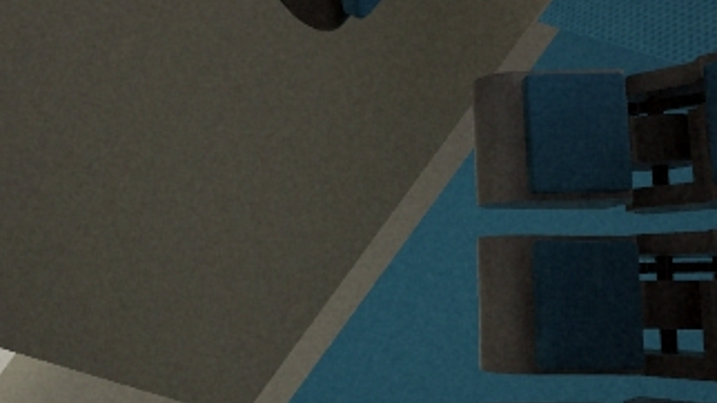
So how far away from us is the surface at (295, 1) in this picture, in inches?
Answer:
Its depth is about 4.5 inches.
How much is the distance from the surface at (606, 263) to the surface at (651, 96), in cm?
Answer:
I'd say 3.7 centimeters.
